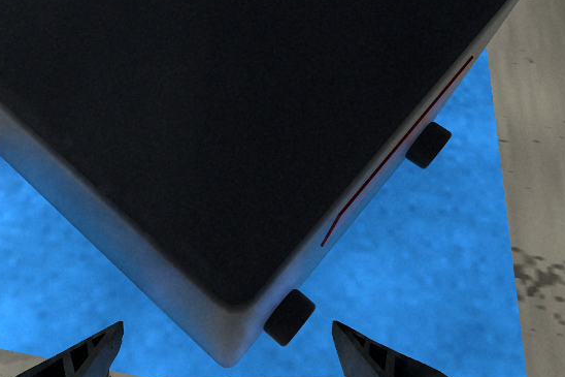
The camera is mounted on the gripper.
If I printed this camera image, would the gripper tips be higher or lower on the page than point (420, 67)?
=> Lower
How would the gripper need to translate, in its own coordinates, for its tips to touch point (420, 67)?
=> Right by 57 millimeters, up by 77 millimeters, forward by 17 millimeters
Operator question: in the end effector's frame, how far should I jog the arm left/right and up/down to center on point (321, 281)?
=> Right by 49 millimeters, down by 36 millimeters
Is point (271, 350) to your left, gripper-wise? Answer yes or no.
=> No
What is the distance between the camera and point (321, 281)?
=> Approximately 249 millimeters
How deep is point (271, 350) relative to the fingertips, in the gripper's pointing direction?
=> Approximately 69 millimeters
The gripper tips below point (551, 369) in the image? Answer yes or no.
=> No
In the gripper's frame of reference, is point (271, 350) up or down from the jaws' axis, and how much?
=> Down by 60 millimeters
